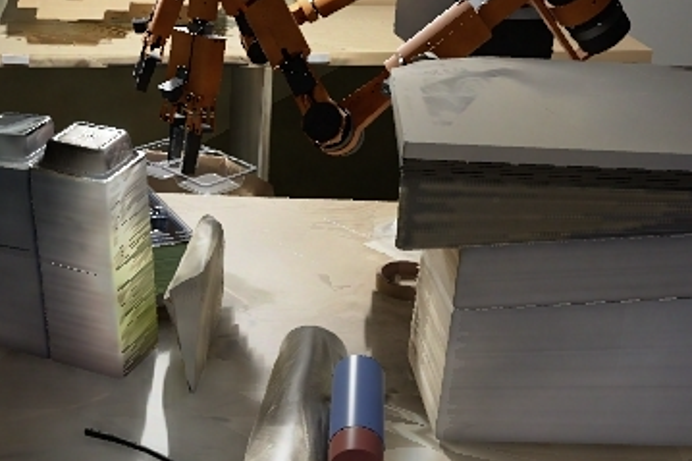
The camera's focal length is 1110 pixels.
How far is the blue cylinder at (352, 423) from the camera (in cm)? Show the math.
Real span ≈ 5.4 cm
Endpoints: (330, 423), (385, 423)
Apparent span = 385 - 330 = 55 px
Depth = focal length · real span / apparent span = 1110 · 5.4 / 55 = 109.0 cm
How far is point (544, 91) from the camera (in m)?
1.241
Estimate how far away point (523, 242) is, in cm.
114.8
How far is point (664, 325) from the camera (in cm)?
121.7
